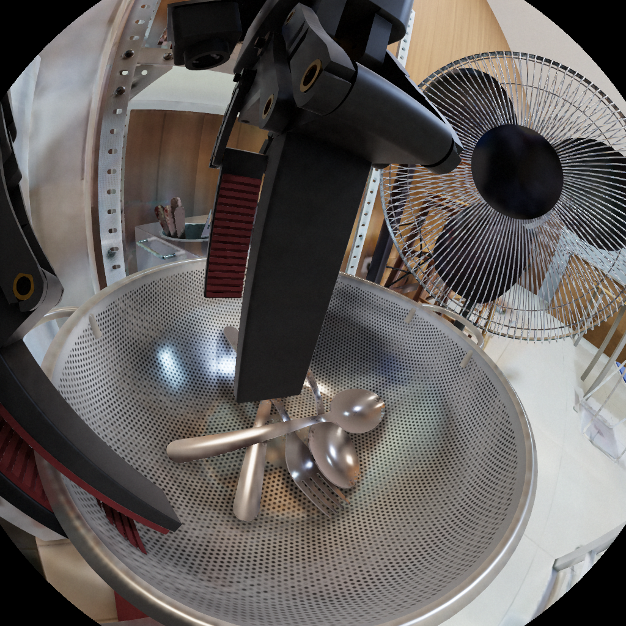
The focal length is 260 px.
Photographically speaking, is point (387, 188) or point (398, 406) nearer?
point (398, 406)

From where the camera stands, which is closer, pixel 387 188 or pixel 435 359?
pixel 435 359

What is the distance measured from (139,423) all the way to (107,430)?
3.0cm

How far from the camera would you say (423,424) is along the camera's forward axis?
0.609ft

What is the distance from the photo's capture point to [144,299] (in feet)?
0.551

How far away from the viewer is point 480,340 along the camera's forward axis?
0.624ft

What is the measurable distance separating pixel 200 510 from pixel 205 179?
67.2 centimetres

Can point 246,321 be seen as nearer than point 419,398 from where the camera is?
Yes

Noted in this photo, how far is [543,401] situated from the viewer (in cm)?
102.7

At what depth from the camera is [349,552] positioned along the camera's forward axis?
0.095 meters

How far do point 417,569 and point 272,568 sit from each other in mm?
65

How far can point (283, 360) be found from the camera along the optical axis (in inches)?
2.96

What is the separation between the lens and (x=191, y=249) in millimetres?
311

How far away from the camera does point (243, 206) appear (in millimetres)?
128

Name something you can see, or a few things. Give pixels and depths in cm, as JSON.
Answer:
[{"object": "fan", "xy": [576, 187], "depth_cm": 17.9}, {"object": "metal utensil", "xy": [246, 500], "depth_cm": 12.1}]

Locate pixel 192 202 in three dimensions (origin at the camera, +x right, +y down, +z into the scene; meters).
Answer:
(-0.305, -0.282, 0.572)

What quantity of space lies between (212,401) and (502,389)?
0.221 meters

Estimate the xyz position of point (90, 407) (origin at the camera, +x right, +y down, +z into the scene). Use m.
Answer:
(-0.116, 0.049, 0.094)
